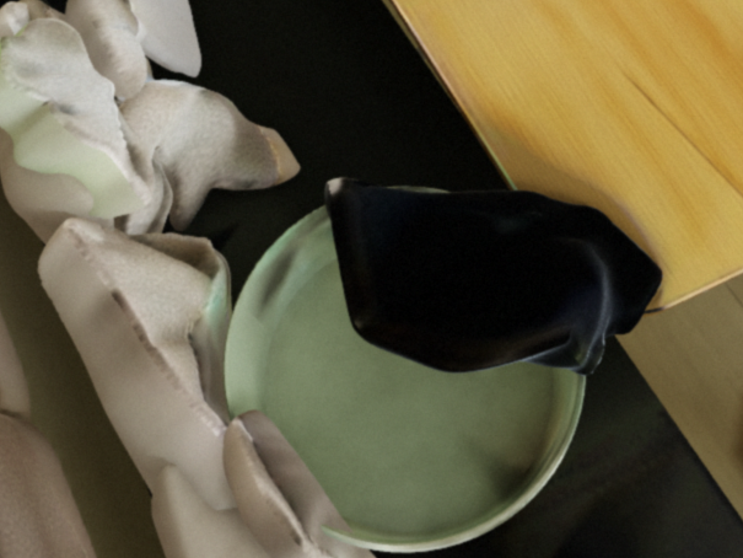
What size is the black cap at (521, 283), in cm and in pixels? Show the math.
True size ≈ 18.8 cm
Opposite edges: (340, 271), (655, 293)
Apparent size = √((655 − 340)² + (293 − 271)²) = 316 px
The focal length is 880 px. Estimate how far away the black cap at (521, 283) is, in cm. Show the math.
Depth = focal length × true size ÷ apparent size = 880 × 18.8 ÷ 316 = 52.4 cm
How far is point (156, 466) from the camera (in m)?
0.52
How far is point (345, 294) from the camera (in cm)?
48.9
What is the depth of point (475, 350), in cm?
45.8
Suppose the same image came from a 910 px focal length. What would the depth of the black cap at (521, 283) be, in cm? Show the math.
Depth = focal length × true size ÷ apparent size = 910 × 18.8 ÷ 316 = 54.1 cm
